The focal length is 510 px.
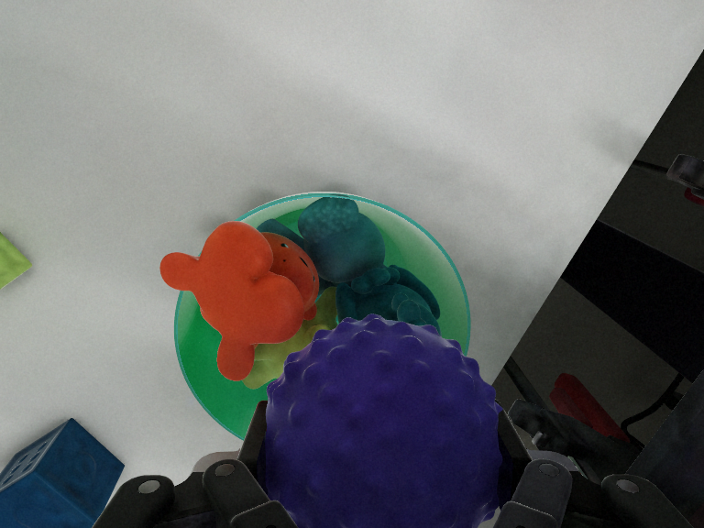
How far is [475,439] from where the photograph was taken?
147 mm

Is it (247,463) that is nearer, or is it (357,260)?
(247,463)

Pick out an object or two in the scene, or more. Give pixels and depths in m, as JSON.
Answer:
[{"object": "orange toy", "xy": [258, 303], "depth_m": 0.215}]

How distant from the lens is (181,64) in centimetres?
28.6

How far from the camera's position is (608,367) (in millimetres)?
1124

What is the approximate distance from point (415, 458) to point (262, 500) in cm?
4.2

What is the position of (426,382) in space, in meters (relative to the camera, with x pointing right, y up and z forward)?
(0.022, -0.034, 0.148)

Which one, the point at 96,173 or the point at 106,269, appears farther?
the point at 106,269

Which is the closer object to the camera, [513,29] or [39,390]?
[513,29]

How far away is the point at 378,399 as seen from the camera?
0.142 metres

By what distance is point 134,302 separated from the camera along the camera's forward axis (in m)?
0.333

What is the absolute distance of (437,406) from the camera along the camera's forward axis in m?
0.143

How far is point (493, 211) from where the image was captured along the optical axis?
33.1cm

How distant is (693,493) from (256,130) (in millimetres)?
324

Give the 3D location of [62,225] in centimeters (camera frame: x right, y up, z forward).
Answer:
(-17.7, 2.3, 31.2)

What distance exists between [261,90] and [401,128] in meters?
0.085

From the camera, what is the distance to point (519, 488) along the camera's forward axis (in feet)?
0.425

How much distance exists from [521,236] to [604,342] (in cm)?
89.7
